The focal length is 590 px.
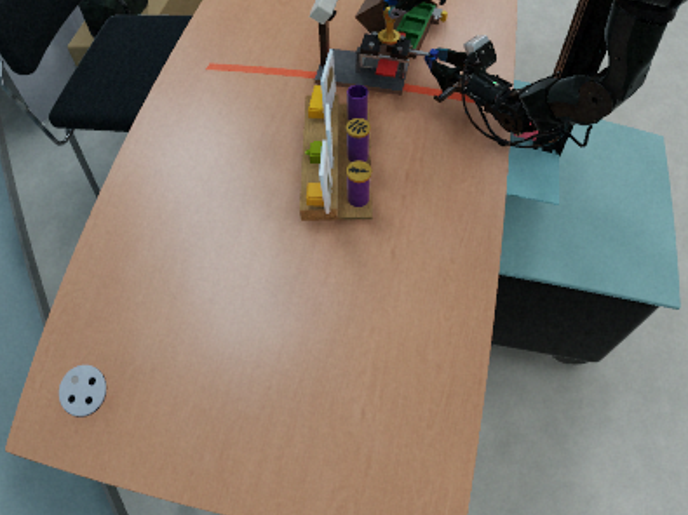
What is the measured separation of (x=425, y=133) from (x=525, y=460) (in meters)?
0.938

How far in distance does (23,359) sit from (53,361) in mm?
565

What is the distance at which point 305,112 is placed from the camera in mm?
1050

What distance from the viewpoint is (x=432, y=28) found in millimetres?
1211

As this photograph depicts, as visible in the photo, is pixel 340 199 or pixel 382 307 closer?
pixel 382 307

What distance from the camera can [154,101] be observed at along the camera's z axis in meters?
1.123

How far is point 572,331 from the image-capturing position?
135.7cm

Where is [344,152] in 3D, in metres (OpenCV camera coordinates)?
(-0.001, -0.185, 1.033)

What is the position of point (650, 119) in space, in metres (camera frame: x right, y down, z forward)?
(1.184, -0.574, 2.078)

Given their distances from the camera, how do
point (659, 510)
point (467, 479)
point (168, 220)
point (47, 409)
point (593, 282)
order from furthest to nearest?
point (659, 510) → point (593, 282) → point (168, 220) → point (47, 409) → point (467, 479)

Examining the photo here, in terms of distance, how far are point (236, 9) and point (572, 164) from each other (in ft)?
2.751

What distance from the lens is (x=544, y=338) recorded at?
142.4cm

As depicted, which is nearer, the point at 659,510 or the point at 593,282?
the point at 593,282

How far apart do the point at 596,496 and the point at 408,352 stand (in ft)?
3.140

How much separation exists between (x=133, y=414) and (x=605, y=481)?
1264 millimetres

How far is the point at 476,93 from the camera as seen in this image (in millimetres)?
1002

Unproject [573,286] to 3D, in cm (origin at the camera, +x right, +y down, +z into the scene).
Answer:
(46.6, 5.1, 114.3)

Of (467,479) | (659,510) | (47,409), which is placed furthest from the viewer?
(659,510)

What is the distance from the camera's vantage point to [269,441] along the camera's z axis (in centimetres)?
80.1

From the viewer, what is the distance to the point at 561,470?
4.789 ft

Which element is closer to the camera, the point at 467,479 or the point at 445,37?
the point at 467,479

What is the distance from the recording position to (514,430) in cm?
151.9

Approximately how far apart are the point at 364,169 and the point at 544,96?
12.02 inches
